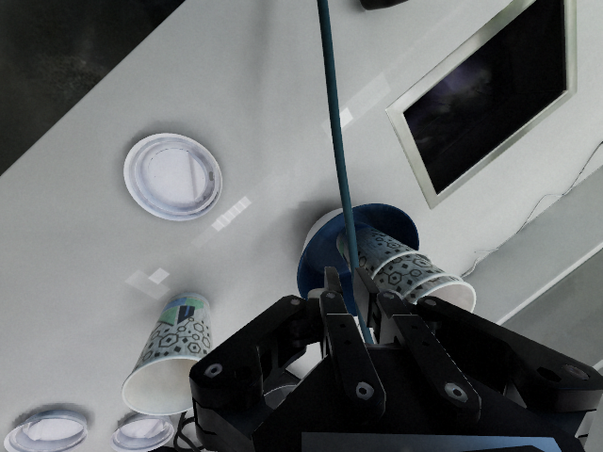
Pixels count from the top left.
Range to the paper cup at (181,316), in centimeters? 28.4 centimeters.
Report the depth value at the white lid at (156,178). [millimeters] 262 millimeters.
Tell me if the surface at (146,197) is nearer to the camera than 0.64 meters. Yes.
